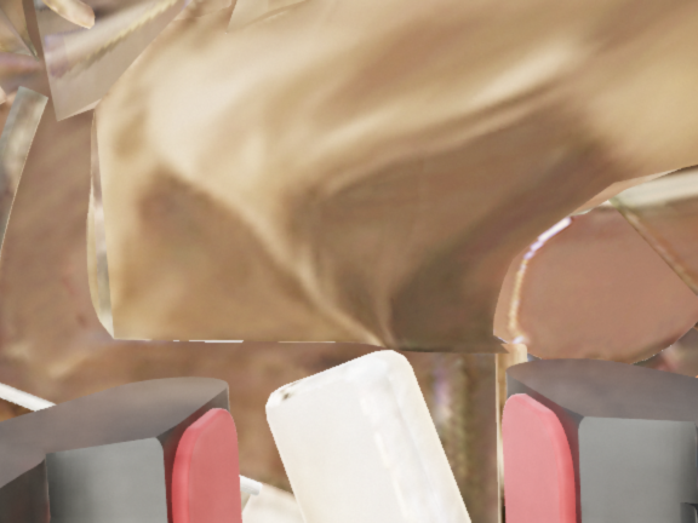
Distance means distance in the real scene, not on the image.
I'd like to know the distance between pixel (601,362) and pixel (319,515).
about 0.064 m
At what distance from the camera does pixel (455,251) appear?
about 0.149 m
how far is it pixel (455,251) to pixel (343,87)
about 0.038 m
From the camera, how far is pixel (276,312)?
about 0.147 m
